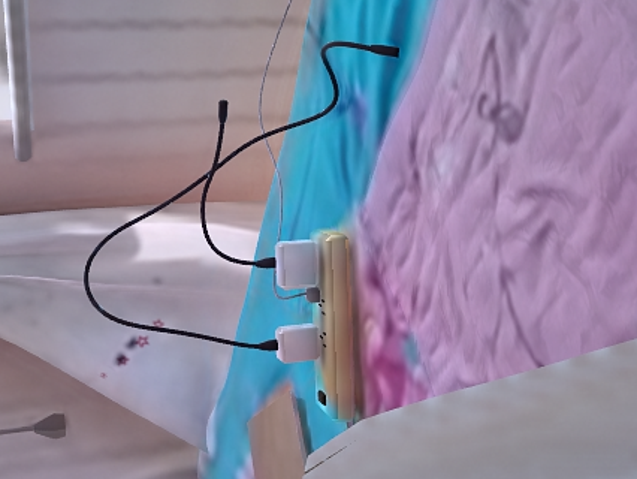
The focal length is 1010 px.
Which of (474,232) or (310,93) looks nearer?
(474,232)

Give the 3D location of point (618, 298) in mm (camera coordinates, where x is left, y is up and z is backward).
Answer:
(-156, -31, -523)

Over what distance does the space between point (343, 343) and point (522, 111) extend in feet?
1.36

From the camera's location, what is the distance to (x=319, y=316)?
100.1cm

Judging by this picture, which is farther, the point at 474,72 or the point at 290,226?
the point at 290,226

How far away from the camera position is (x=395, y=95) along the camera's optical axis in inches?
31.73

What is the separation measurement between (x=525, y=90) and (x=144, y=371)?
1241mm

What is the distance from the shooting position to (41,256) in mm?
1742

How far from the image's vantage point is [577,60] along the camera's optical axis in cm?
55.0

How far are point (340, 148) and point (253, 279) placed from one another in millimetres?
405

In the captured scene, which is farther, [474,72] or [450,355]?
[450,355]

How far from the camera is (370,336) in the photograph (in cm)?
94.1

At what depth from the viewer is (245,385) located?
146.8cm

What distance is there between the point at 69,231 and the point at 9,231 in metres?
0.10

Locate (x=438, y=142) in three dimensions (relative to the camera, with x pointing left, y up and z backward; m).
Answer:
(-0.087, 0.070, -0.727)

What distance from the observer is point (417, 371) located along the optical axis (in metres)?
0.84

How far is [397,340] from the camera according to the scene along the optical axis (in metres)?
0.88
